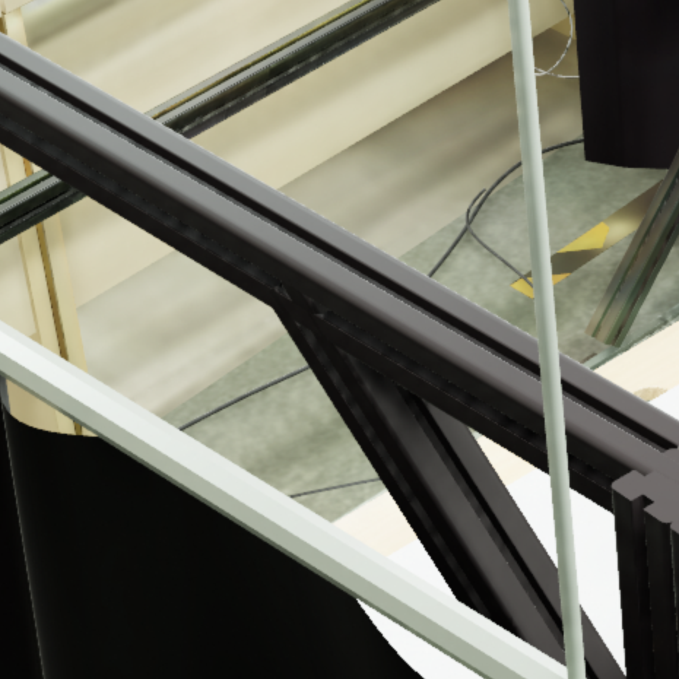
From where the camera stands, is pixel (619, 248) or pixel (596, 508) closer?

Pixel (596, 508).

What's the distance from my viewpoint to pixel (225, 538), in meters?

Around 1.82 m.

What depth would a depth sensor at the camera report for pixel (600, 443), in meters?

Around 1.67 m.

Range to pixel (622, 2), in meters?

Around 5.12 m.

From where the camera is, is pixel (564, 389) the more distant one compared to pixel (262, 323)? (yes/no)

No.

